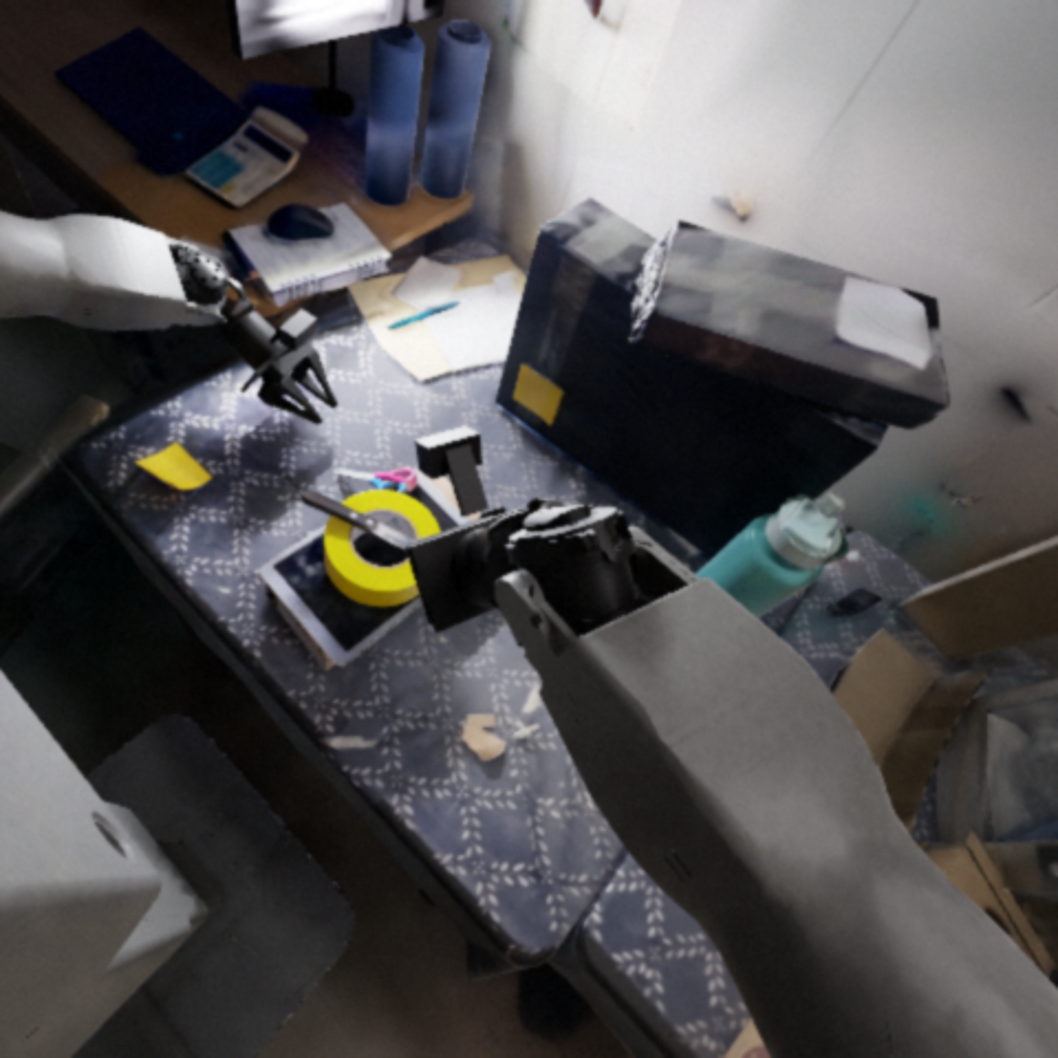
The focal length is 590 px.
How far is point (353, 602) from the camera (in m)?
0.687
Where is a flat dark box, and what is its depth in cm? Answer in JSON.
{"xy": [832, 336], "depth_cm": 58.5}
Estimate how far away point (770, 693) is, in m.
0.250
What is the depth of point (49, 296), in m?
0.590
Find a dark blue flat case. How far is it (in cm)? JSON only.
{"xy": [173, 91], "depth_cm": 105.7}
